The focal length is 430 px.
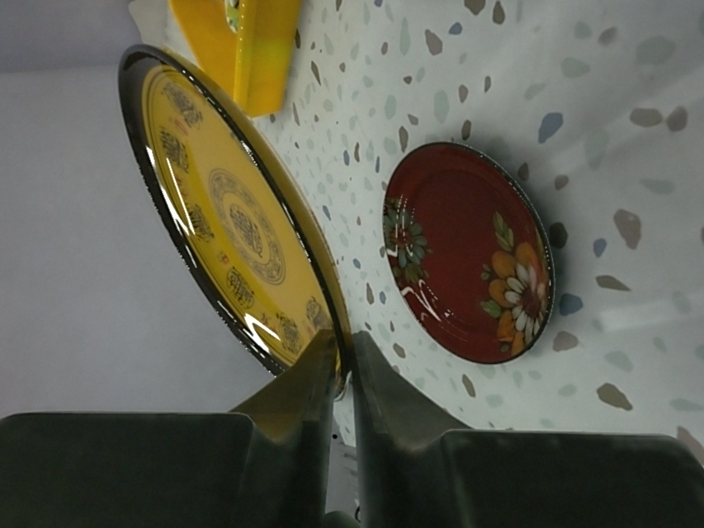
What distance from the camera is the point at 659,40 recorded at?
7.22 inches

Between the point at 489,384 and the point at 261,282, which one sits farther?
the point at 489,384

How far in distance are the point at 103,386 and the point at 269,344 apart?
524 mm

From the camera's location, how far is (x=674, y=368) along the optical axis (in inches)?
8.56

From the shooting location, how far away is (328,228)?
0.51m

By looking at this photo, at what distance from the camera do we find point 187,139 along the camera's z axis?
0.18 meters

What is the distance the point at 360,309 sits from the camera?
1.644 ft

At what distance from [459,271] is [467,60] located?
5.58 inches

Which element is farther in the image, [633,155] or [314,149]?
[314,149]

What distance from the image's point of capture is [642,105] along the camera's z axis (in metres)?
0.20

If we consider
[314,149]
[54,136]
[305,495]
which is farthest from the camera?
[54,136]

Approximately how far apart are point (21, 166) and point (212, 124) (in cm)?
67.2

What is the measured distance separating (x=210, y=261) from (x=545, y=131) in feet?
0.65

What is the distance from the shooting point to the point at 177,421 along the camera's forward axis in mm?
35

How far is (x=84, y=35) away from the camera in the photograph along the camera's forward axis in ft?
2.17

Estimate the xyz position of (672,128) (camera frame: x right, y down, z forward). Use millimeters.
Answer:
(138, -58, 189)

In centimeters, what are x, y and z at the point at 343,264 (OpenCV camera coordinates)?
(-1.0, 0.0, 50.3)
